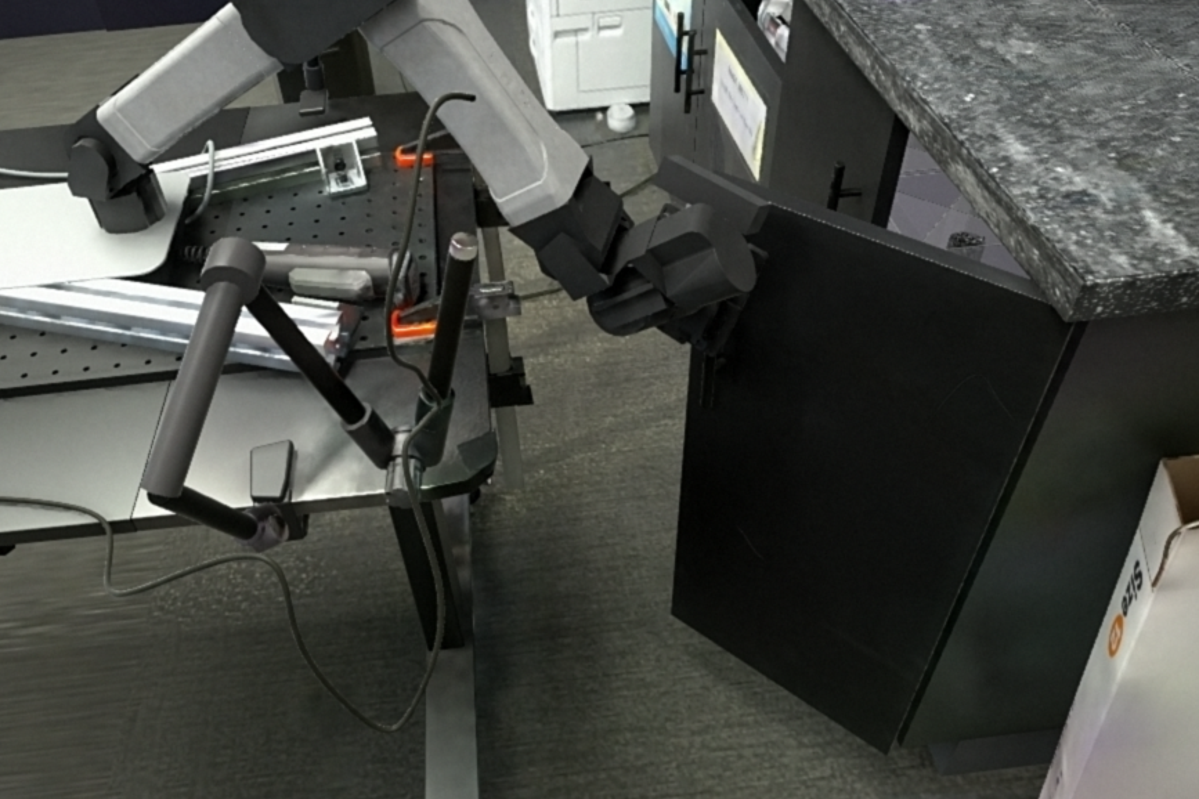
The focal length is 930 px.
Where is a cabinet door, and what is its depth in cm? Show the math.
Location: (869, 546)
Edges: (687, 400), (985, 529)
Size in the image = sqrt((985 - 687)**2 + (529 - 400)**2) = 325 px
Actual size ~ 30.6 cm
Depth = focal length * actual size / size in the image = 930 * 30.6 / 325 = 87.6 cm
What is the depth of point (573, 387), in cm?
177.5
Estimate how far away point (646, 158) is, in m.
2.369
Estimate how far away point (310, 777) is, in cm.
125.8
